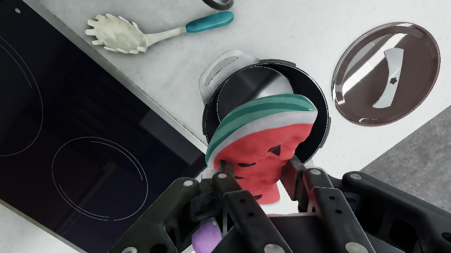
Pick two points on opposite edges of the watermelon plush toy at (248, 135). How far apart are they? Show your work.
Physical span ≈ 5.2 cm
Opposite edges: (219, 123), (293, 155)
Span in the image = √((293 − 219)² + (155 − 123)²) = 81 px
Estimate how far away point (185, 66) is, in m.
0.281
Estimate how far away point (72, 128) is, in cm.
31.8
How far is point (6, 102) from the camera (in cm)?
30.9
